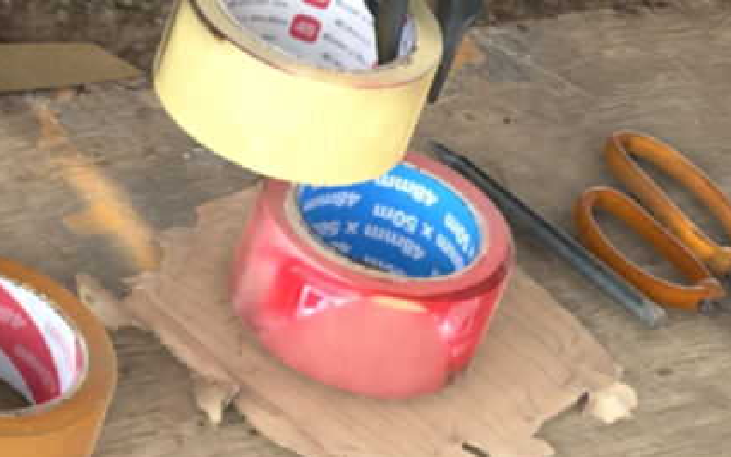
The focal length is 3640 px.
The pale yellow tape roll at column 271, row 91 appears at a camera distance of 1.3 metres.
Of the surface at column 23, row 23 and the red tape roll at column 318, row 329, nearest the camera position is the red tape roll at column 318, row 329.
The depth of the surface at column 36, row 421 is 1.3 metres.
From the pale yellow tape roll at column 271, row 91 to the red tape roll at column 318, row 329 it is 0.1 metres.
The distance from the camera to the surface at column 400, row 215 comes out to 1.4 metres.
